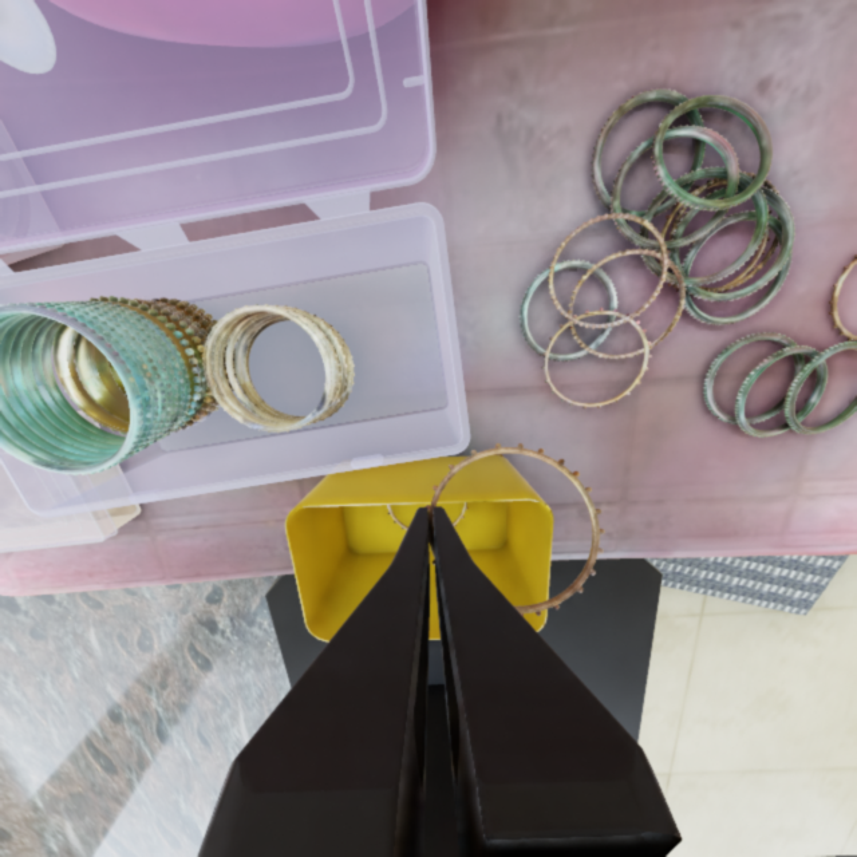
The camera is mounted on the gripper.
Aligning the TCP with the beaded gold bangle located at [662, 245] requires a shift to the right.
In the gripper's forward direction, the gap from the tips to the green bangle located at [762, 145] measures 0.116m.
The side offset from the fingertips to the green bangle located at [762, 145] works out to 0.158m right.
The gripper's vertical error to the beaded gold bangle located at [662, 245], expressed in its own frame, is 0.080m up.
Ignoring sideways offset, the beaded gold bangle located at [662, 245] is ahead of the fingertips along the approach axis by 0.103m.
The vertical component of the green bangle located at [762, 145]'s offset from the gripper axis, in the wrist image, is 0.121m up.
